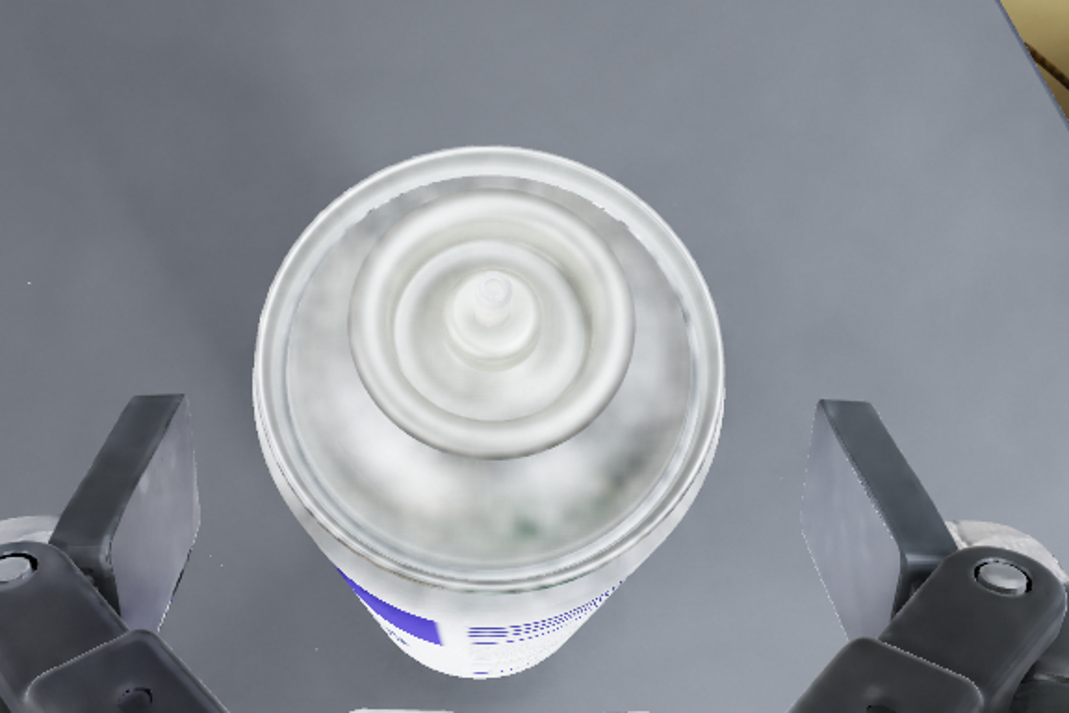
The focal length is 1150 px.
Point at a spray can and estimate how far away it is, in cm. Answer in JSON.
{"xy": [539, 350], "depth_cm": 13.0}
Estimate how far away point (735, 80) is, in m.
0.346
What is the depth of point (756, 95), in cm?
34.4
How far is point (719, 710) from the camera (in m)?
0.287
